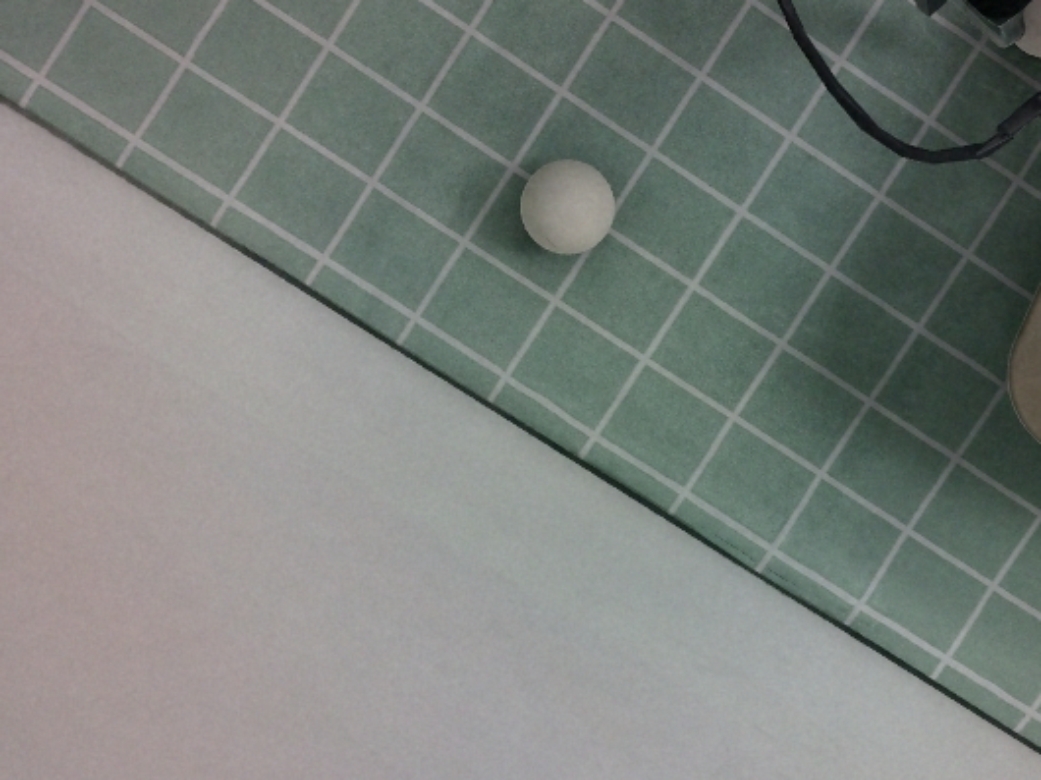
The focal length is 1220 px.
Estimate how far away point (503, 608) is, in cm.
29.0
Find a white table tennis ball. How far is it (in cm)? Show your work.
Pixel: (568, 205)
Opposite edges: (520, 206), (614, 206)
Span in pixels = 614 - 520 = 94 px
True span ≈ 3.9 cm
Depth = focal length × true span / span in pixels = 1220 × 3.9 / 94 = 50.6 cm
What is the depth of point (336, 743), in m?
0.18
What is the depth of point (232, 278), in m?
0.47
